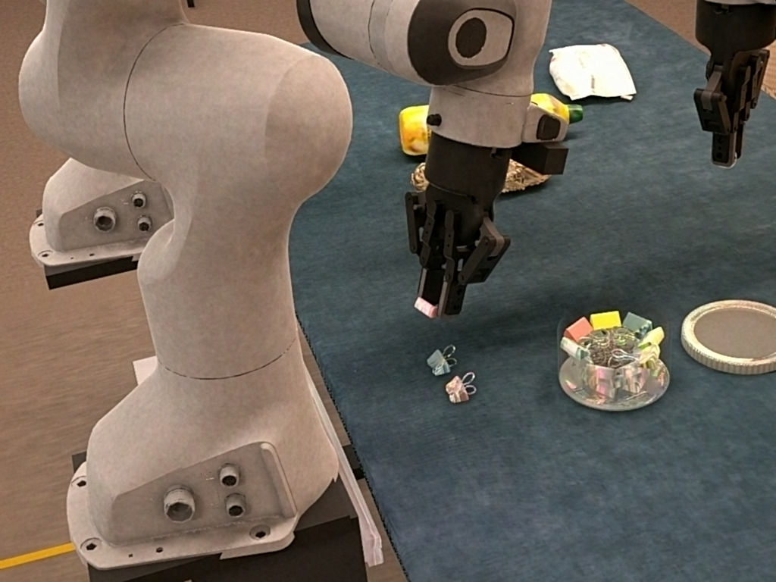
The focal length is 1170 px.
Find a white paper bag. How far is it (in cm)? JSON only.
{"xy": [595, 67], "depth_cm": 160.8}
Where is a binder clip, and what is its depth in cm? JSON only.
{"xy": [578, 330], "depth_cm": 106.6}
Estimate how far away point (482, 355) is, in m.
1.11
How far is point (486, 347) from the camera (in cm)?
112.5
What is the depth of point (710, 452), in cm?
96.9
